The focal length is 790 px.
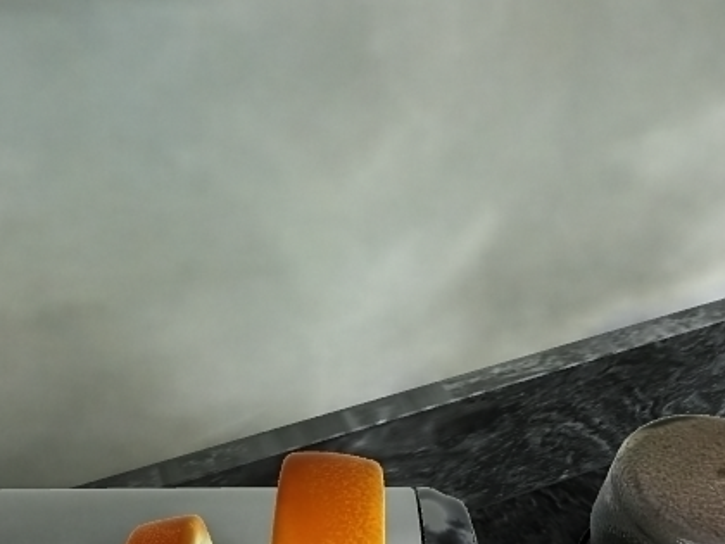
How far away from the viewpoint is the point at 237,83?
1.031ft

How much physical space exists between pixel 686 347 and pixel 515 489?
13.7cm

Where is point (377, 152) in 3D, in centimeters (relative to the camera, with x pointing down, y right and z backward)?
(-5.2, 0.5, -35.7)

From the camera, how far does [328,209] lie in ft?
1.189

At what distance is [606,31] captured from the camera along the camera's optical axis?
372 mm

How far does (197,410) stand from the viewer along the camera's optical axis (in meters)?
0.394

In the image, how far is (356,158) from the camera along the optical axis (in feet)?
1.161

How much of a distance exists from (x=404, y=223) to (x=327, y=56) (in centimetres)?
9.4

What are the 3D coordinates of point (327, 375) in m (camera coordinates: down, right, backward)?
(0.055, -0.020, -0.416)

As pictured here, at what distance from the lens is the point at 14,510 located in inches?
10.92

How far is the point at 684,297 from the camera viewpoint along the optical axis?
0.500 metres

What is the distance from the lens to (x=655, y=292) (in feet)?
1.595

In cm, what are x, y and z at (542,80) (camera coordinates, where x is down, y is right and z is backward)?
(-8.6, 8.1, -37.2)

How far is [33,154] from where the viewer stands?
0.296 metres
